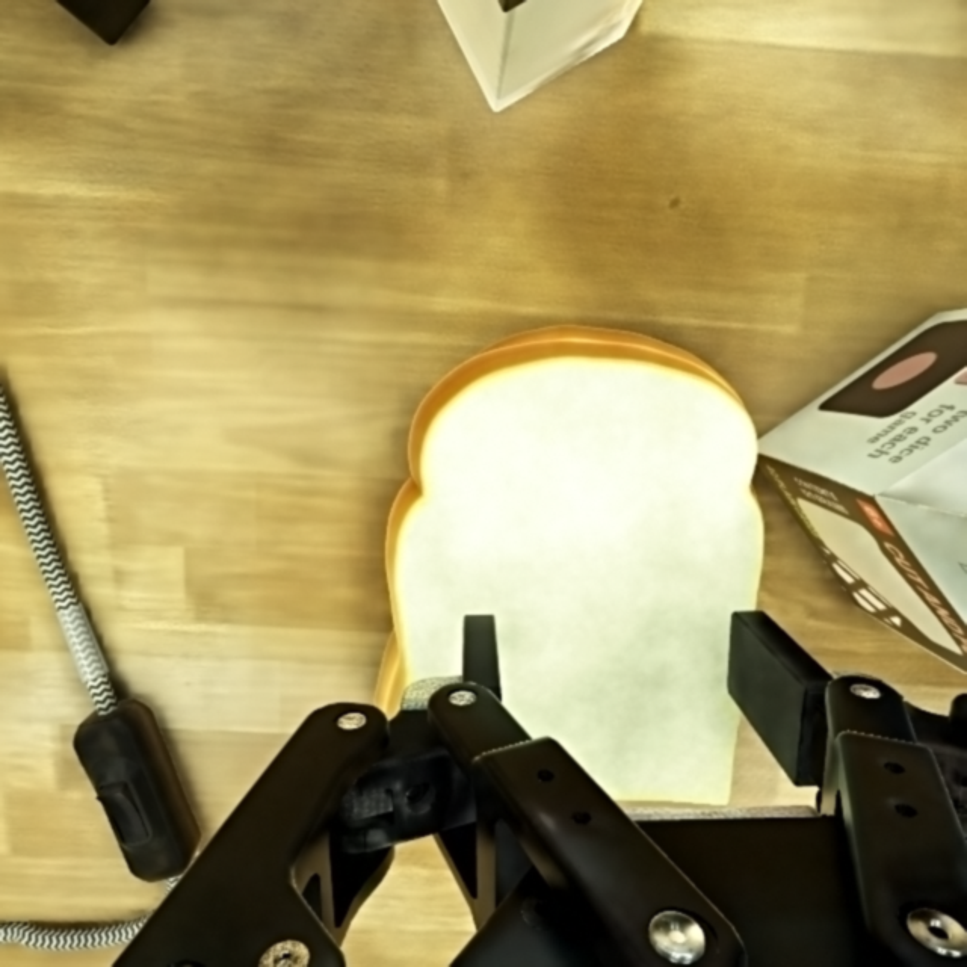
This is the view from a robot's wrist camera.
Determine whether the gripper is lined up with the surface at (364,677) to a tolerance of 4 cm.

Nope.

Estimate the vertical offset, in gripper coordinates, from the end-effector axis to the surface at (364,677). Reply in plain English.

You'd move 4.2 cm down.

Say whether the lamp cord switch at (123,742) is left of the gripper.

Yep.

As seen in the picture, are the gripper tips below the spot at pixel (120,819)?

Nope.

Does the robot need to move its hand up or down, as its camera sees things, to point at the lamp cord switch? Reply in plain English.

Down in the wrist-cam view.

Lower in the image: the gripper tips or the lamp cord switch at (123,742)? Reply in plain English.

In the image, the lamp cord switch at (123,742) appears lower than the gripper tips.

